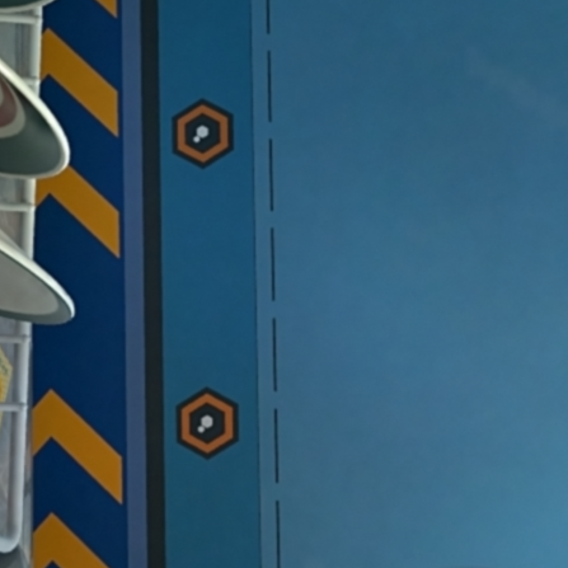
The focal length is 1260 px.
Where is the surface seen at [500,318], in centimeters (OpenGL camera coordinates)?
(14.1, -2.2, -82.3)

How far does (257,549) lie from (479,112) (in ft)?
1.063

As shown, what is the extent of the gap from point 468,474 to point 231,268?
0.209 metres

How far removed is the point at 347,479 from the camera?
2.689 feet

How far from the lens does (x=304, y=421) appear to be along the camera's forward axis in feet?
2.726

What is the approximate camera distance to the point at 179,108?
88.1 cm

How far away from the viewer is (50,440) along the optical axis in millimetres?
854

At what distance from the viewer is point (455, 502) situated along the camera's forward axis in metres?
0.807

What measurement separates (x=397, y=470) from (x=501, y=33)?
11.73 inches

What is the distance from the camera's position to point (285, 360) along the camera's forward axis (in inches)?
33.06

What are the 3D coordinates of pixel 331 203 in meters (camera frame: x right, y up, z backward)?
(0.032, 0.053, -0.854)

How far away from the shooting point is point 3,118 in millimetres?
406

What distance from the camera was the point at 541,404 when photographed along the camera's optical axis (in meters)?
0.809

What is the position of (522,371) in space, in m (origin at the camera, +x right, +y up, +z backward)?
(0.155, -0.057, -0.815)

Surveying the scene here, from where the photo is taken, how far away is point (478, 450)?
31.90 inches
